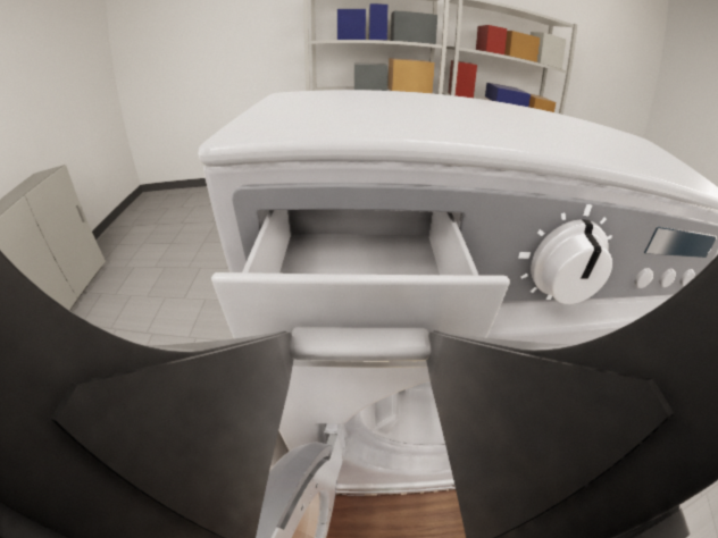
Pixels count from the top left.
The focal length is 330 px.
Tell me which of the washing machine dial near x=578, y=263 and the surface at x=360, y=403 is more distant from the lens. The surface at x=360, y=403, it's more distant.
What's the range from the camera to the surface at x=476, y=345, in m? 0.066 m.
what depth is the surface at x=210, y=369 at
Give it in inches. Close to 2.0 in.
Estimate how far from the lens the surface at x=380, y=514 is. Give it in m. Maybe 0.371 m.
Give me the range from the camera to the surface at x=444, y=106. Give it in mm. 184 mm from the camera.
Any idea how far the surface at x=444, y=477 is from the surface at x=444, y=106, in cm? It's about 42.8 cm.
